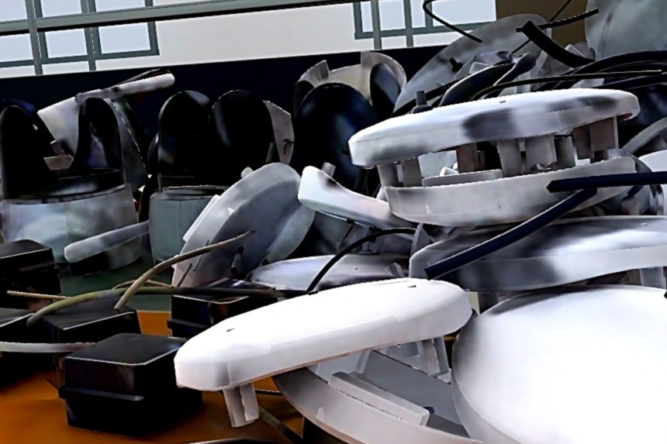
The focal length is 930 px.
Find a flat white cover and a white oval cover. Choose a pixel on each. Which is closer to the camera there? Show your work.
Flat white cover: at (232, 370), depth: about 27.8 cm
White oval cover: at (512, 124), depth: about 35.8 cm
Depths: 27.8 < 35.8
Closer: flat white cover
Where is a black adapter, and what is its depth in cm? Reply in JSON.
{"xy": [108, 369], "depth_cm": 40.0}
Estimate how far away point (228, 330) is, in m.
0.303
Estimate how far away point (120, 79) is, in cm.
240.8
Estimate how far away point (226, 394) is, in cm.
29.9
